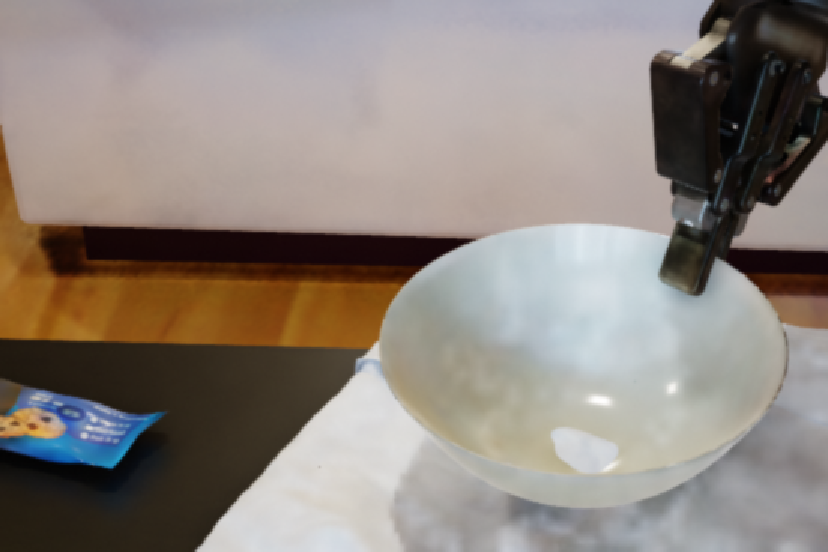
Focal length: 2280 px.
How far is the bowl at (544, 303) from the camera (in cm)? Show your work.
Actual size ~ 16.4 cm
Edge pixels: (380, 366), (787, 366)
Size in pixels = 787 - 380 = 407 px
Depth = focal length * actual size / size in pixels = 2280 * 16.4 / 407 = 91.9 cm
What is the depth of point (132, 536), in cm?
97.0
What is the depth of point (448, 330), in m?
0.97
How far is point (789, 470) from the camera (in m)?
0.94
